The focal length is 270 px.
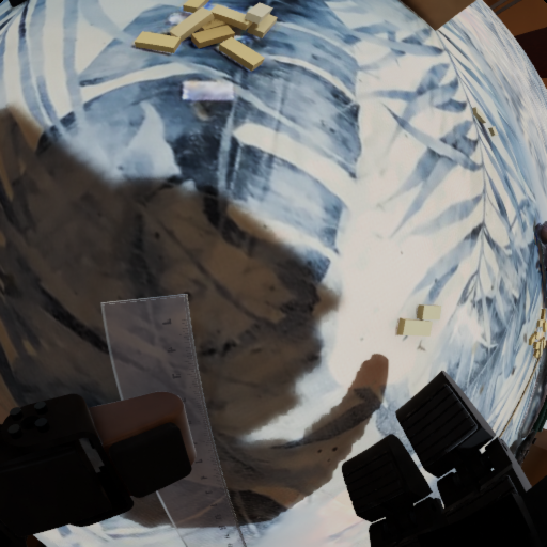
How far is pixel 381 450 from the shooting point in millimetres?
74

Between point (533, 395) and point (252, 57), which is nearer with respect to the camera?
point (252, 57)

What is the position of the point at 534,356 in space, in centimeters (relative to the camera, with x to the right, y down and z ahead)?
(28.0, 8.9, 17.5)

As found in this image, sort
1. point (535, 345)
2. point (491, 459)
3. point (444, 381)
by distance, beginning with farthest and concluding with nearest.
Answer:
1. point (535, 345)
2. point (444, 381)
3. point (491, 459)

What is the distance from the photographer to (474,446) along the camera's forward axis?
53 mm

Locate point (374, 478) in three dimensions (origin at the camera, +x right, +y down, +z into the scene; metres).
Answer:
(0.035, 0.070, 0.067)

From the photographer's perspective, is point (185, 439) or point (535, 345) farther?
point (535, 345)

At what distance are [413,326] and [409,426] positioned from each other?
48 millimetres

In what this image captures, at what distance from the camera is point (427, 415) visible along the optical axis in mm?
67

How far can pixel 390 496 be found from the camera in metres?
0.058

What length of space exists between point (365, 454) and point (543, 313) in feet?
0.891

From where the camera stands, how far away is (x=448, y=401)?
0.210 ft

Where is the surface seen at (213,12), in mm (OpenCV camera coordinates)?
(-26, -113, 73)

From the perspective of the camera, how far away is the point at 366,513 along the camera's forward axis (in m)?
0.062

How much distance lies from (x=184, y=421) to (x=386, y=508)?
0.247 feet

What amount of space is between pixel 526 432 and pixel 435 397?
0.321 meters

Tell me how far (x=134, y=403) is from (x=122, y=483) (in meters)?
0.026

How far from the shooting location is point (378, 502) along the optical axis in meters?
0.060

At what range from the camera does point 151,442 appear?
0.175 ft

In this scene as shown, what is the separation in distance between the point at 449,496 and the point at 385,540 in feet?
0.093

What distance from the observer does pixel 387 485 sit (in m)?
0.063

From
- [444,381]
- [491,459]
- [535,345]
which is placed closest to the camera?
[491,459]

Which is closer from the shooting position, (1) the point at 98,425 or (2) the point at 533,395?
(1) the point at 98,425
